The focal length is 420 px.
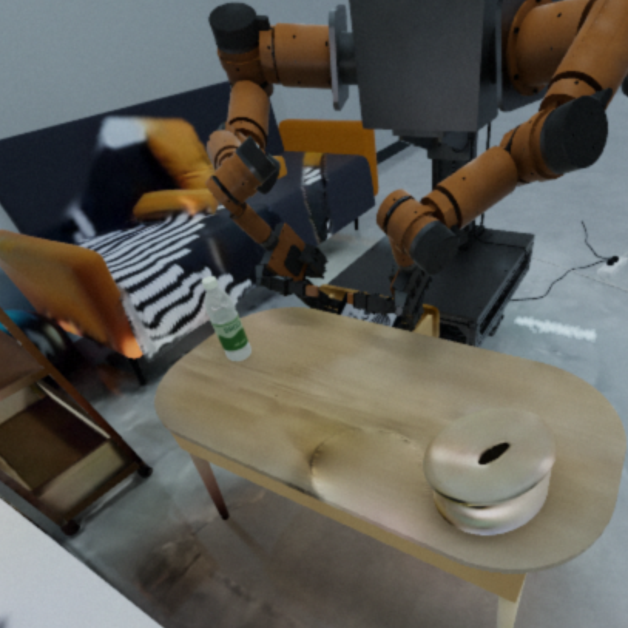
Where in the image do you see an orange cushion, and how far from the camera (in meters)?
(192, 199), 2.243 meters

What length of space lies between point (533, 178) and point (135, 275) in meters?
1.486

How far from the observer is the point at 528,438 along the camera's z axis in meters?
0.583

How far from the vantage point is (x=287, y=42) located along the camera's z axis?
1.319 meters

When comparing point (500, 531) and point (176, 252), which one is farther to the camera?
point (176, 252)

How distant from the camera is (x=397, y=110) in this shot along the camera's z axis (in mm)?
1239

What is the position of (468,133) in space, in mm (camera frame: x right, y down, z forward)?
(482, -505, 1348)

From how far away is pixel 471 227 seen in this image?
60.15 inches

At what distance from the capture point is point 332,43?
4.101ft

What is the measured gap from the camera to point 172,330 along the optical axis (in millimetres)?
1826

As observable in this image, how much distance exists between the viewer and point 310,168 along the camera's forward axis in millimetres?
2694

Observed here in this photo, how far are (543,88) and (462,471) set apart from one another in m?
0.981

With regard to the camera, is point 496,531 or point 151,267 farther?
point 151,267

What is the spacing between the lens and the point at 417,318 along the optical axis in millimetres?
1065

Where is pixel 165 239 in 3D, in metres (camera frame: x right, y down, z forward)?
(-0.591, -0.257, 2.067)

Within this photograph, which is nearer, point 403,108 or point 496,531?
point 496,531

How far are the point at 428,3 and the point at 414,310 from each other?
2.165 ft

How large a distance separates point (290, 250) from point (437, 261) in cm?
52.9
